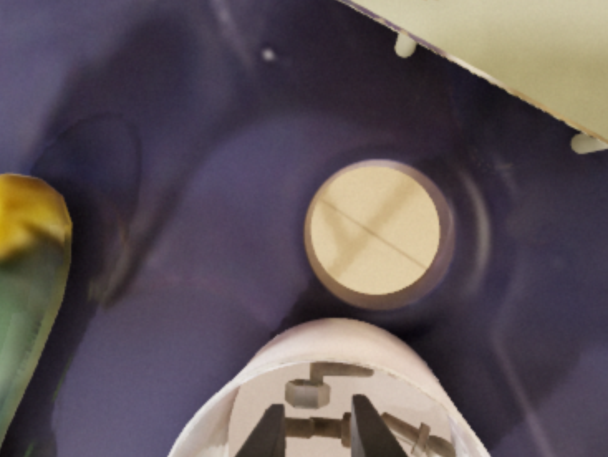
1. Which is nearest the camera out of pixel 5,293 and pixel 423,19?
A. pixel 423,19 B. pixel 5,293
A
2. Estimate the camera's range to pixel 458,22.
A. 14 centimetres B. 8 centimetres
B
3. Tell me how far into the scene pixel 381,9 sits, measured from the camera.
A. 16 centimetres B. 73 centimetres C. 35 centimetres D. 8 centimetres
D
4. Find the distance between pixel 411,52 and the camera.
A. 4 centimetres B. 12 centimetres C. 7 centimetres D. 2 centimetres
B
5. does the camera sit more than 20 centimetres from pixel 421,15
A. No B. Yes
A
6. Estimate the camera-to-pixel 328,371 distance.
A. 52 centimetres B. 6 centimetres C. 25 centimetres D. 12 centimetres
D
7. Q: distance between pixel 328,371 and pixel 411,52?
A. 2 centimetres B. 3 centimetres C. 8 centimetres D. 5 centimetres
C
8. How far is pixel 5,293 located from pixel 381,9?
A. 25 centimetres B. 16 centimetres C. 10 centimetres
C
